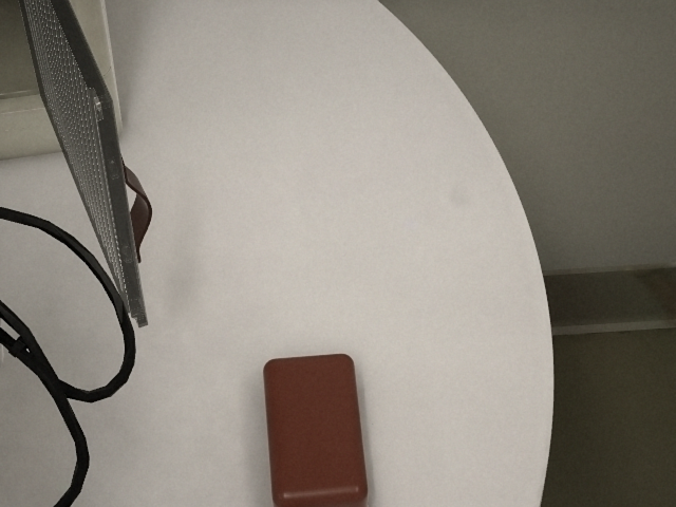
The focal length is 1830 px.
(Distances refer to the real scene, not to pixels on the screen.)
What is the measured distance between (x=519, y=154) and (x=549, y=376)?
0.69m

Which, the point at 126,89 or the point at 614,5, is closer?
the point at 126,89

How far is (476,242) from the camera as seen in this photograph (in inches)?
46.38

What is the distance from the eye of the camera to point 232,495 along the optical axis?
1.07 m

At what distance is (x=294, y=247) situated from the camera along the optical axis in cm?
117.7

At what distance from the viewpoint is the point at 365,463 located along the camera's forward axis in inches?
42.61

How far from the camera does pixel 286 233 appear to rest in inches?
46.60

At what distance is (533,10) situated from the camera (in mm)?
1627

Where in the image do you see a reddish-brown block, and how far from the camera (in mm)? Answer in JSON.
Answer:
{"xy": [326, 473], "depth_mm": 1037}

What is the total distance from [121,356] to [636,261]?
936mm

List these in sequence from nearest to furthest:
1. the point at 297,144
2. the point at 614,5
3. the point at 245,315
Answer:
the point at 245,315 → the point at 297,144 → the point at 614,5

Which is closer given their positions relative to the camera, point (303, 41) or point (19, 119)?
point (19, 119)

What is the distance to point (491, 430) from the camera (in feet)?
3.59

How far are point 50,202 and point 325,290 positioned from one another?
19.5 cm

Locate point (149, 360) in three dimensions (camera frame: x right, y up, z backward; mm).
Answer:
(-116, -66, -1127)

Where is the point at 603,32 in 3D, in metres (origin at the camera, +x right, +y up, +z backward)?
(0.240, 0.200, -1.657)

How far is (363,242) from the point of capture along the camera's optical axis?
3.868 ft

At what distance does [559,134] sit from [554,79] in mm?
81
